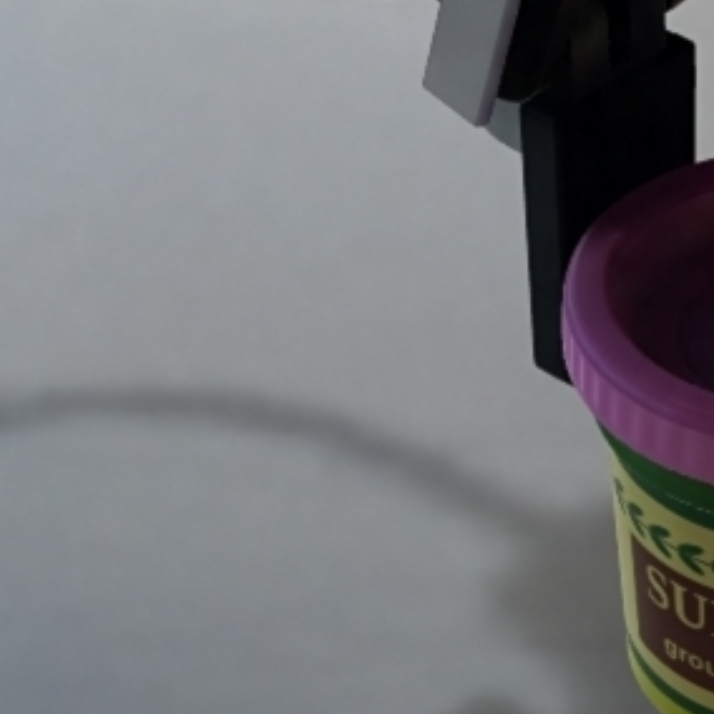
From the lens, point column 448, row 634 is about 32.0 cm away.
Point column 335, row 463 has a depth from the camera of 35.0 cm.
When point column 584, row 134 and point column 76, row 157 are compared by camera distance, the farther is point column 76, row 157.
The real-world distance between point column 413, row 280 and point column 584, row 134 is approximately 12.2 cm.
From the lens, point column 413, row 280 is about 38.4 cm away.
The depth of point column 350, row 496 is 34.4 cm.
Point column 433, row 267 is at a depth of 38.6 cm.
